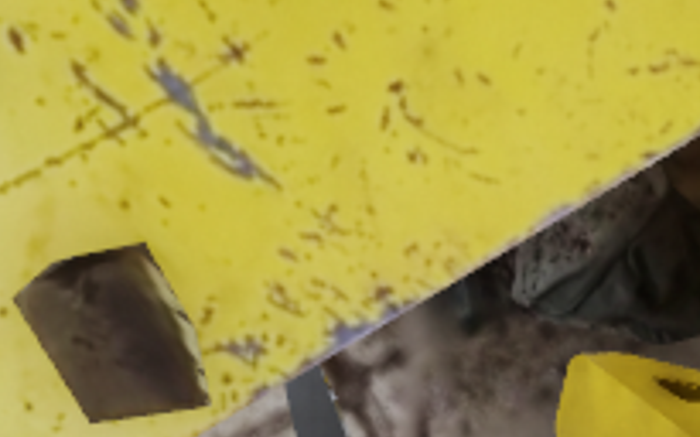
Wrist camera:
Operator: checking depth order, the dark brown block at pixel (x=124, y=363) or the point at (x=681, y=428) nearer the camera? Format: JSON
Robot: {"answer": "point at (x=681, y=428)"}
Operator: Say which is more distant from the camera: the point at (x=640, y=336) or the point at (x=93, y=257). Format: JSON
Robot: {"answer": "point at (x=640, y=336)"}
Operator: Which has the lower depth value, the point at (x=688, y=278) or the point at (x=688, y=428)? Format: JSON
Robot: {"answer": "point at (x=688, y=428)"}
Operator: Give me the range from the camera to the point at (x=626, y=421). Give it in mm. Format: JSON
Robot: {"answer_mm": 85}
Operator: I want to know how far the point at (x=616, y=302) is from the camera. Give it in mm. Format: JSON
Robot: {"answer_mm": 871}
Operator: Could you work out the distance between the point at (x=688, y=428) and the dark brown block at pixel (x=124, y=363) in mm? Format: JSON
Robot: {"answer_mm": 250}
